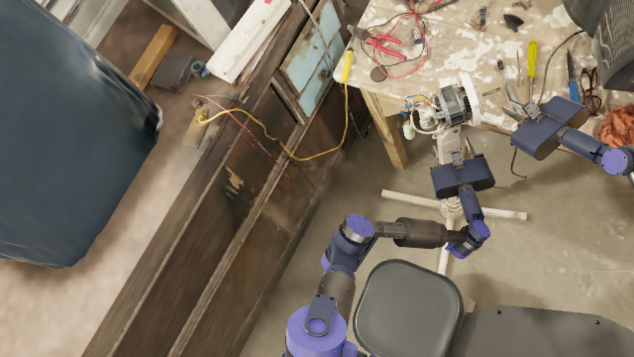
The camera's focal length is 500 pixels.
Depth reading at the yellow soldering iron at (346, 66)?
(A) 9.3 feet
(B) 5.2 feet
B
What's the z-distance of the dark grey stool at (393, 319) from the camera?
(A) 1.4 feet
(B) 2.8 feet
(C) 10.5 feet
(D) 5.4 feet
D
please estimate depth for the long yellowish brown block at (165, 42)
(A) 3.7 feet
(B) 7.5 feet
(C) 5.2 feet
C
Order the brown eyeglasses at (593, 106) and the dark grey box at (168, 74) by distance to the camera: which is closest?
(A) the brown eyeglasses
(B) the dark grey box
A
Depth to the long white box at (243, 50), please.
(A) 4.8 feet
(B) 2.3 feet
A
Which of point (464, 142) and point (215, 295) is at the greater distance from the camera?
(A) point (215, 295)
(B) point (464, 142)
B
